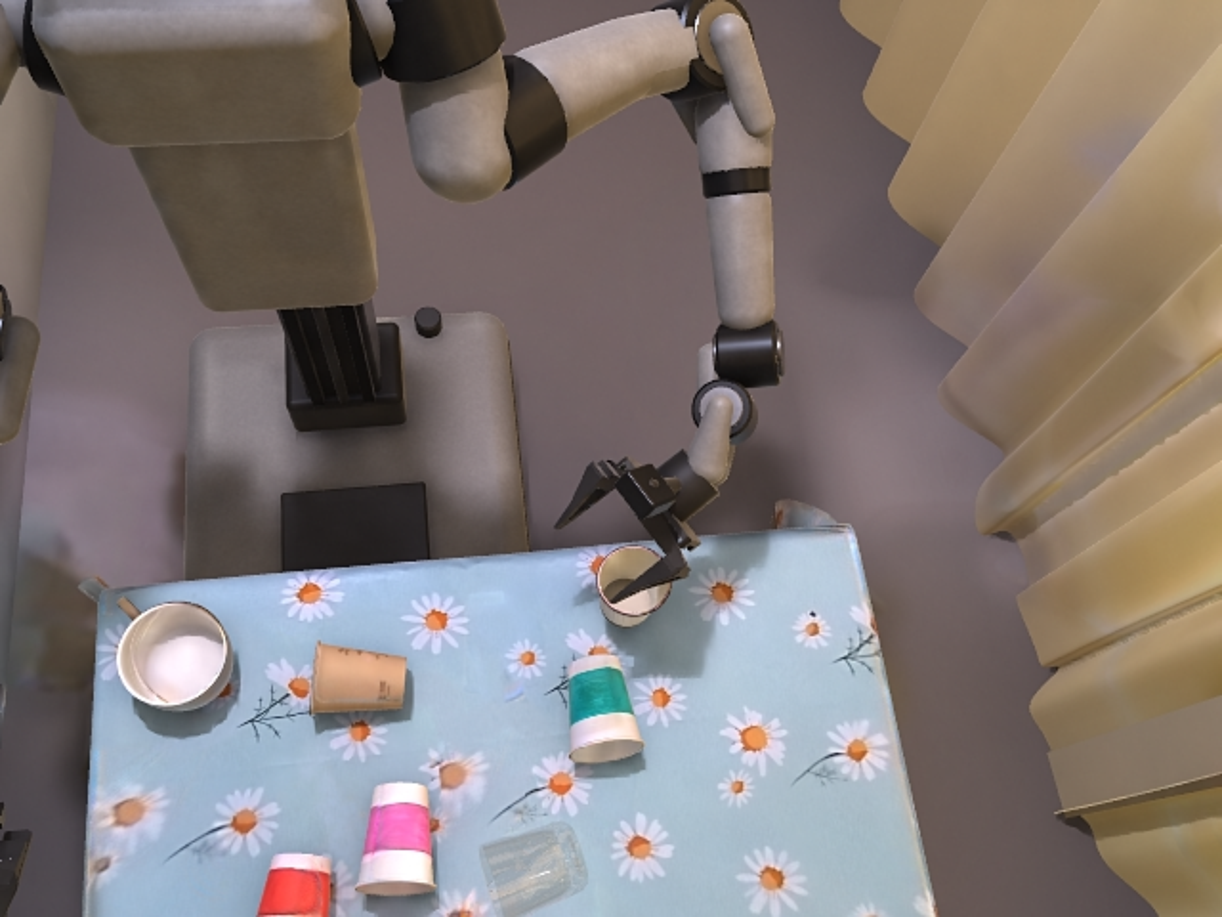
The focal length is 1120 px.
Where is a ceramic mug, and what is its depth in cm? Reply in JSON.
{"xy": [157, 658], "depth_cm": 115.5}
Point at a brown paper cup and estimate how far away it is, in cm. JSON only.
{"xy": [342, 688], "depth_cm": 110.5}
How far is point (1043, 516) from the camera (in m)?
1.76
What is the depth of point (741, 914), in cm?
111.7
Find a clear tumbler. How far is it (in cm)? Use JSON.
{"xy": [547, 870], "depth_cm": 105.0}
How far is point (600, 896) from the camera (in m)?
1.11
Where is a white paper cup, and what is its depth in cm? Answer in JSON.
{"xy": [604, 696], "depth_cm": 112.3}
